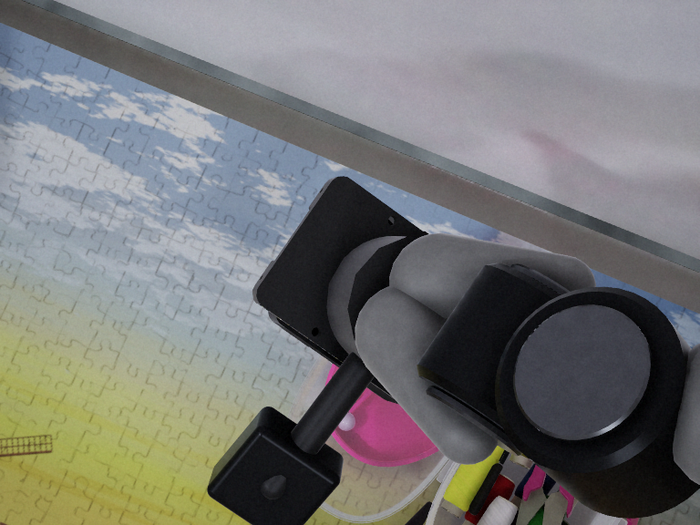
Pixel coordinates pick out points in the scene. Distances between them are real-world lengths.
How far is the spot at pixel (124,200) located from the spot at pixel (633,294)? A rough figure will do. approximately 42 centimeters
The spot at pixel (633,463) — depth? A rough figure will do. approximately 51 centimeters
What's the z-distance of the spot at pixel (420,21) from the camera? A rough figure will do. approximately 69 centimeters
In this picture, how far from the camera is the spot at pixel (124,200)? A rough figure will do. approximately 88 centimeters
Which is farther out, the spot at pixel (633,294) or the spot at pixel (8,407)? the spot at pixel (8,407)
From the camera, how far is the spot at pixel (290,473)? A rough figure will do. approximately 66 centimeters
